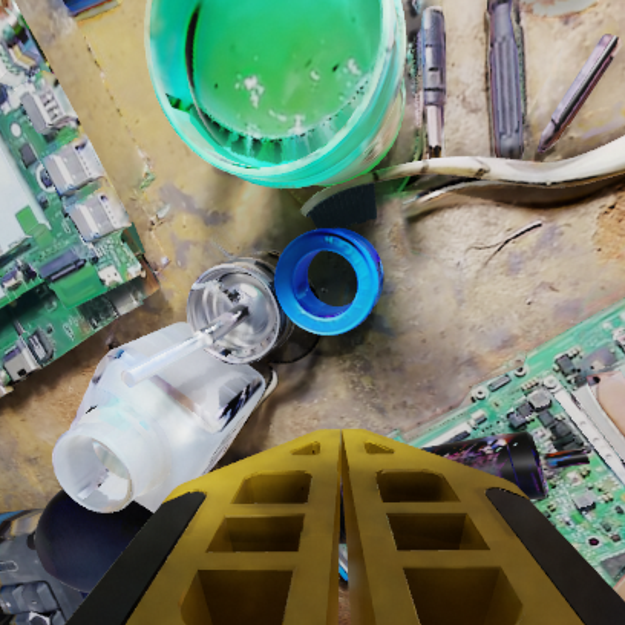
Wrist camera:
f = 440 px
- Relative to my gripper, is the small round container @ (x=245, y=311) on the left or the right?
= left
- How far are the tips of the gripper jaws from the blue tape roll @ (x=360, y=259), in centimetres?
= 8
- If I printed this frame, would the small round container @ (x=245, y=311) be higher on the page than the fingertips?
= yep
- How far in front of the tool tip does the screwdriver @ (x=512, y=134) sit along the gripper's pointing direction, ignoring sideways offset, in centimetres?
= 9
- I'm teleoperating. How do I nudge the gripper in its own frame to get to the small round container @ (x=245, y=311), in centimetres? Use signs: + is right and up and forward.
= -4, -1, +9
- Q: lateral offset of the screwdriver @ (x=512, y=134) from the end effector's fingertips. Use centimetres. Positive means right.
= +6
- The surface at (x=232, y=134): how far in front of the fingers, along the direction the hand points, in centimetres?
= 6
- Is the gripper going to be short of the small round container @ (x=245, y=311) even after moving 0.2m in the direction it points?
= nope
